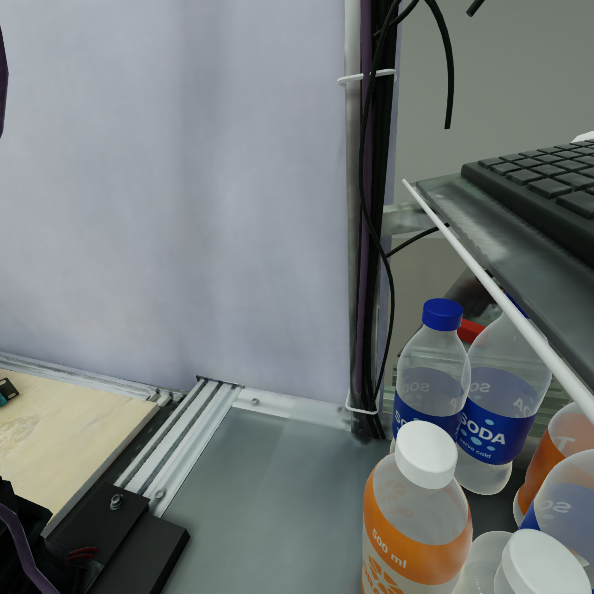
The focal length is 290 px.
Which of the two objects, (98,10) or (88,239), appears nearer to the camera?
(98,10)

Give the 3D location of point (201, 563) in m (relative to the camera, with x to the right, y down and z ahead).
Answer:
(-0.096, 0.267, 0.287)

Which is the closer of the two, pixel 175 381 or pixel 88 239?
pixel 88 239

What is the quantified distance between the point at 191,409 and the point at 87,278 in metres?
0.29

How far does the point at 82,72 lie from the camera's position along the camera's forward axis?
0.32m

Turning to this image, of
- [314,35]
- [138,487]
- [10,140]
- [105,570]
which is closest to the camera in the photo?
[314,35]

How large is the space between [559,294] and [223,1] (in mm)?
342

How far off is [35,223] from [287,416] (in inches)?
20.23

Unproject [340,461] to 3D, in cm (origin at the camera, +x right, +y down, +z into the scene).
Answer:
(5.5, 20.9, 36.4)

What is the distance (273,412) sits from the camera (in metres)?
0.44

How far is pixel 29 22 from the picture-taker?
1.035ft

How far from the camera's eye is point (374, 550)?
0.18 m

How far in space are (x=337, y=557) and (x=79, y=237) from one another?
548mm

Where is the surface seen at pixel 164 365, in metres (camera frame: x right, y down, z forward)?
(-0.256, 0.132, 0.549)

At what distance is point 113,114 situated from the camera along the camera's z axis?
337mm

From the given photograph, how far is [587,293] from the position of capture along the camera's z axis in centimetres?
8.8

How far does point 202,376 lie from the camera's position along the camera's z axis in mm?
521

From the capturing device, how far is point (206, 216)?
0.36m

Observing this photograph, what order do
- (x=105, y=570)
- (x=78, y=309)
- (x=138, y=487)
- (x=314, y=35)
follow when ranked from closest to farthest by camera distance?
1. (x=314, y=35)
2. (x=105, y=570)
3. (x=138, y=487)
4. (x=78, y=309)

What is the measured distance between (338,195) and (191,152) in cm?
17.8

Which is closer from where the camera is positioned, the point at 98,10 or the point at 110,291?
the point at 98,10

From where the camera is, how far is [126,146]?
0.35 meters

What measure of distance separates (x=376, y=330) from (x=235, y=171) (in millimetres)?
238
